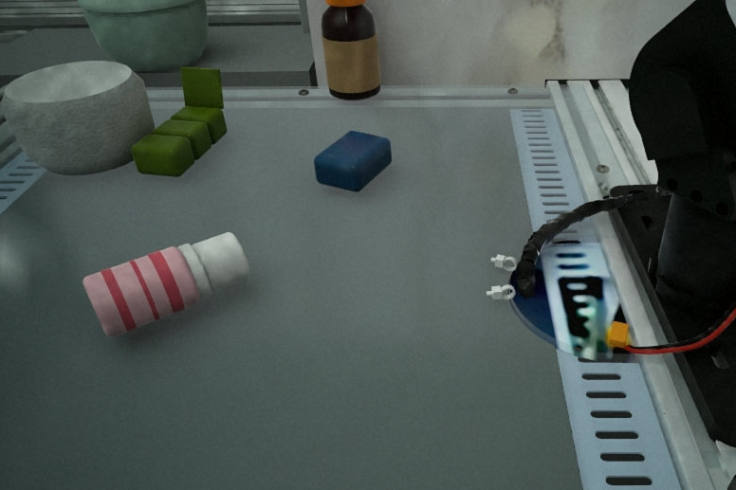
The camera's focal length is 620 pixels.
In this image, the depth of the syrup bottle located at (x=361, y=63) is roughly fifty-two centimetres.
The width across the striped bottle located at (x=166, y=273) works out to three centimetres.
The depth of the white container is forty centimetres.
